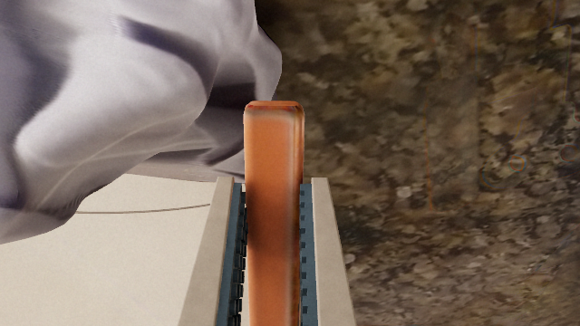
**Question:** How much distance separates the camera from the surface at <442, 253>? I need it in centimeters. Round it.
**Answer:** 36

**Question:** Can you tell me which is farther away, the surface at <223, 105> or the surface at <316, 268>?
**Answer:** surface at <223, 105>

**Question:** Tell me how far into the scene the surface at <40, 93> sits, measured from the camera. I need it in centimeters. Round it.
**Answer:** 17

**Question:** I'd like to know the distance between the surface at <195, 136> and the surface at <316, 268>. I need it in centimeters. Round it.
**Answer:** 13

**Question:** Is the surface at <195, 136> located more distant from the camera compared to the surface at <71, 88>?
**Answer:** Yes.

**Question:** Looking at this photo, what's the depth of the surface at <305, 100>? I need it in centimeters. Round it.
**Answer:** 26

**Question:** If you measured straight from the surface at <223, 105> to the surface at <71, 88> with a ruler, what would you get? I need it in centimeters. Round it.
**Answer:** 6

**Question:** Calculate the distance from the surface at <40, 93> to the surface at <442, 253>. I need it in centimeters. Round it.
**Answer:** 29

